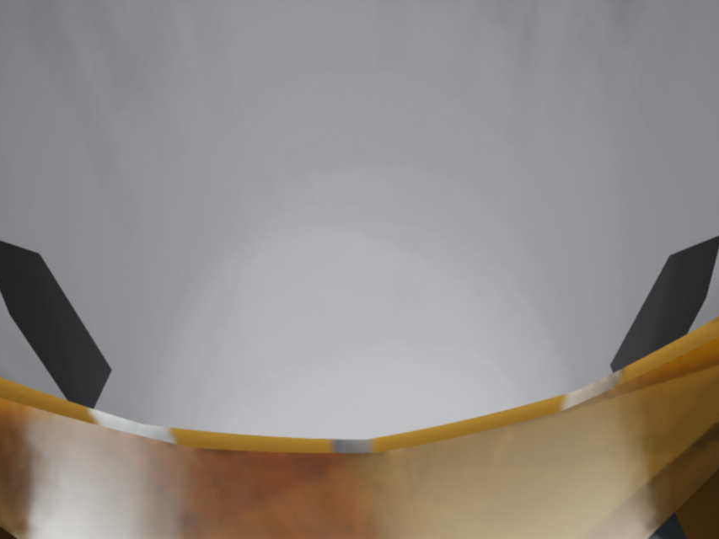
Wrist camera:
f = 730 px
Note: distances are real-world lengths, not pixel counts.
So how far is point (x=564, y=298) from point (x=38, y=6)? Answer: Estimated: 7.2 centimetres.
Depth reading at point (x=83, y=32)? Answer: Its depth is about 7.0 centimetres.
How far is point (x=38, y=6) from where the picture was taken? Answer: 6.5 centimetres.
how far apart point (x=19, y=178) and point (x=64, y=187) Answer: The distance is about 0.7 centimetres.
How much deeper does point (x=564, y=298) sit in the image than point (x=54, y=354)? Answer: Depth difference is 2.2 centimetres.
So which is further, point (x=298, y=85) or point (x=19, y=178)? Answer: That would be point (x=298, y=85).
